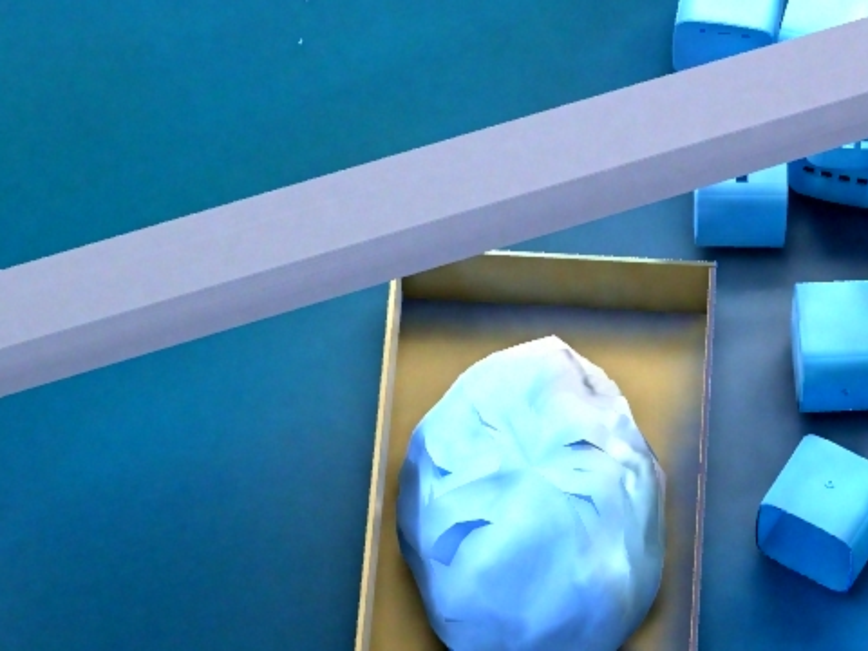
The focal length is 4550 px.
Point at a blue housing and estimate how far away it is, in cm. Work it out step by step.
Pixel: (830, 360)
Edges: (840, 282), (845, 410)
Span in the image = sqrt((845 - 840)^2 + (410 - 282)^2) = 128 px
True span: about 9.2 cm
Distance = focal length * true span / span in the image = 4550 * 9.2 / 128 = 327.0 cm
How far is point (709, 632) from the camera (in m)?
3.152
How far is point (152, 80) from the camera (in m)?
3.399
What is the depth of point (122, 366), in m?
3.265
